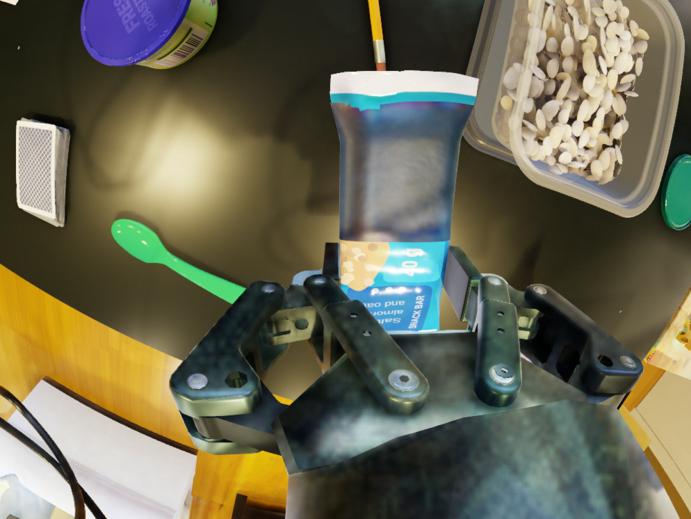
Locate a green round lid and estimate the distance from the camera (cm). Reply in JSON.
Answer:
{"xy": [681, 214], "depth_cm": 25.6}

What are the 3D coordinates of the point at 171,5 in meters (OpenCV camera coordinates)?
(-0.105, -0.152, 0.148)

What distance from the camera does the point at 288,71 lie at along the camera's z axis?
0.22m

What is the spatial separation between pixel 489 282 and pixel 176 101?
252mm

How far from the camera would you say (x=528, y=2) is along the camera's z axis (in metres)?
0.16

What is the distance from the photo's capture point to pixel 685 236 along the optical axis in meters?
0.27

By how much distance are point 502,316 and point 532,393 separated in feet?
0.09

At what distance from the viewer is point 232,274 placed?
11.29 inches

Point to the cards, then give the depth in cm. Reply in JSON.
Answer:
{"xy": [35, 177], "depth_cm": 22.7}

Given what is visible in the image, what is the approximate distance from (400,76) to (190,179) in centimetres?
19.6

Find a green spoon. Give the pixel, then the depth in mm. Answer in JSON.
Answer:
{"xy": [135, 238], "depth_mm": 269}

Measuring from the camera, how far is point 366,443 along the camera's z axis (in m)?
0.06

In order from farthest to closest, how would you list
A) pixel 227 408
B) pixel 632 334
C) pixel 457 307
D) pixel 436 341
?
pixel 632 334 > pixel 457 307 > pixel 436 341 > pixel 227 408

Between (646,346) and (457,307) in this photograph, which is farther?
(646,346)

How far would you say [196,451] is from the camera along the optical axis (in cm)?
151.5

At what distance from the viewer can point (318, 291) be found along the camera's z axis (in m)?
0.12

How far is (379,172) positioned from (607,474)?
0.13 meters

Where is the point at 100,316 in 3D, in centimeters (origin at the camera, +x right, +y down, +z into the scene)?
(-26.9, 6.2, 30.7)

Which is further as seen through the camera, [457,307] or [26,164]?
[26,164]

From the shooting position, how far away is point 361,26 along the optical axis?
20.8 centimetres
